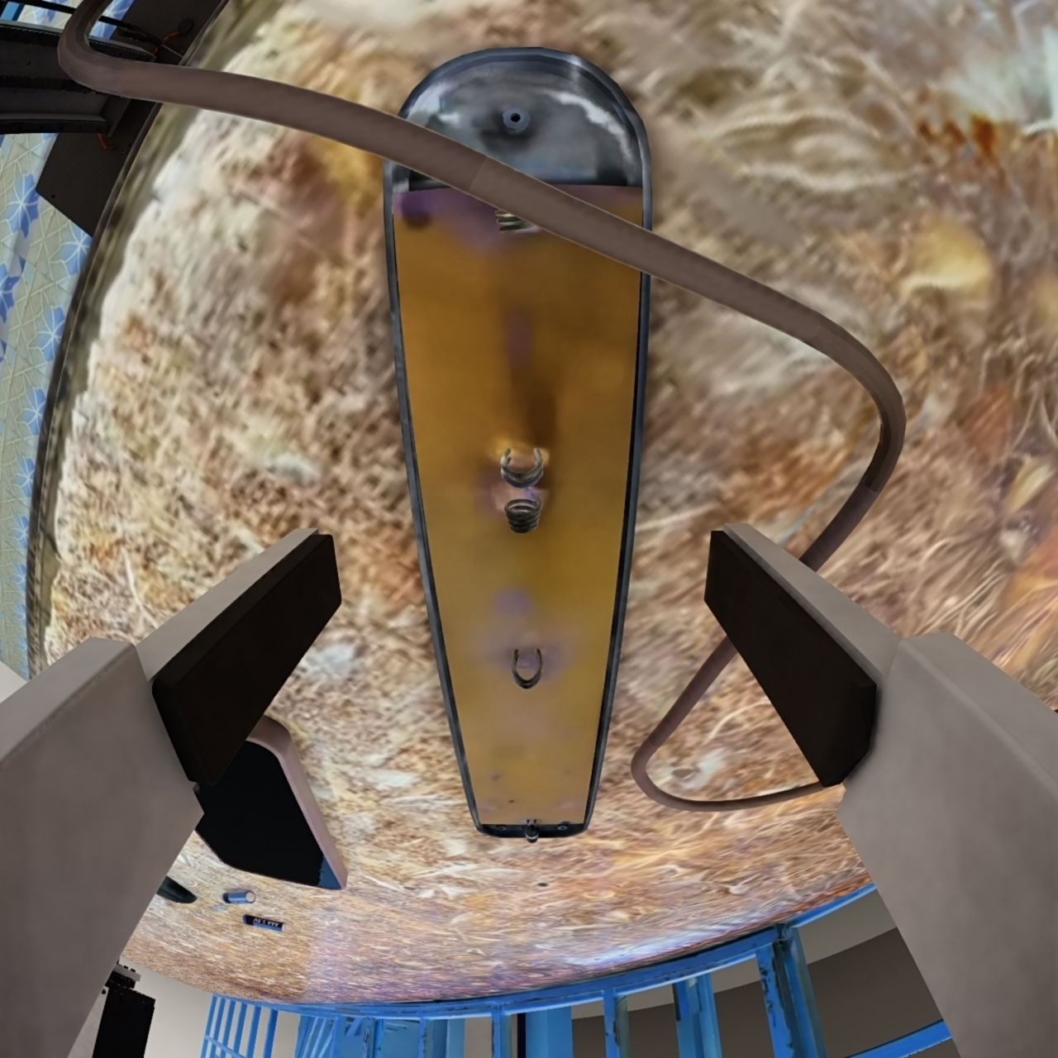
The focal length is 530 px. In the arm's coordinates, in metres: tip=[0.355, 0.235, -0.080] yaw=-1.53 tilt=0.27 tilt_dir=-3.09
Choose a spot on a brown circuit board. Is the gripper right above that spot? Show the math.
Brown circuit board: at (493, 469)
Spot straight below the gripper: (520, 522)
Offset right in the image ≈ -0.005 m
Offset up in the image ≈ 0.006 m
Image right, in the arm's axes = (cos(yaw), sin(yaw)) = (cos(-1.53), sin(-1.53)) = (0.041, -0.999)
Image up, in the arm's axes = (-sin(yaw), cos(yaw)) = (0.999, 0.041)
Move = offset right * image right + offset up * image up = -0.005 * (0.041, -0.999) + 0.006 * (0.999, 0.041) = (0.006, 0.005) m
Target = tip + move = (0.355, 0.235) + (0.006, 0.005) = (0.361, 0.240) m
Length of the move = sqrt(0.006^2 + 0.005^2) = 0.008 m
Lined up (within 0.02 m)? 0.008 < 0.02, so yes
